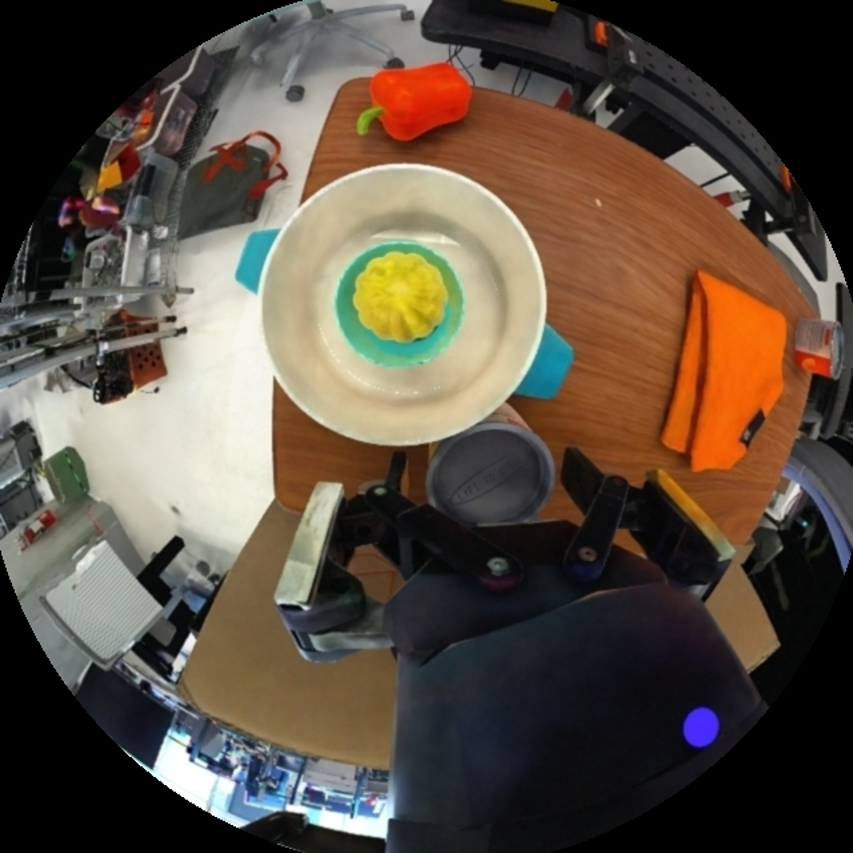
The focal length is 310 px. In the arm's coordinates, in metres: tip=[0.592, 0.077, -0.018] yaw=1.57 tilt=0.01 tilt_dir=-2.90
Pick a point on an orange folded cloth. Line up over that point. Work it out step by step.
Orange folded cloth: at (713, 387)
Spot straight below the gripper: (480, 444)
Gap right in the picture ≈ 0.184 m
Gap up in the picture ≈ 0.045 m
Picture right, in the arm's axes = (cos(yaw), sin(yaw)) = (cos(1.57), sin(1.57)) = (0.001, 1.000)
Picture up, in the arm's axes = (-sin(yaw), cos(yaw)) = (-1.000, 0.001)
Move = gap right × picture right + gap up × picture up = 0.184 × (0.001, 1.000) + 0.045 × (-1.000, 0.001) = (-0.045, 0.184) m
Target = tip + move = (0.592, 0.077) + (-0.045, 0.184) = (0.547, 0.261) m
Length of the move = √((-0.045)² + 0.184²) = 0.189 m
Lined up before moving (within 0.02 m)? 0.189 ≥ 0.02, so no
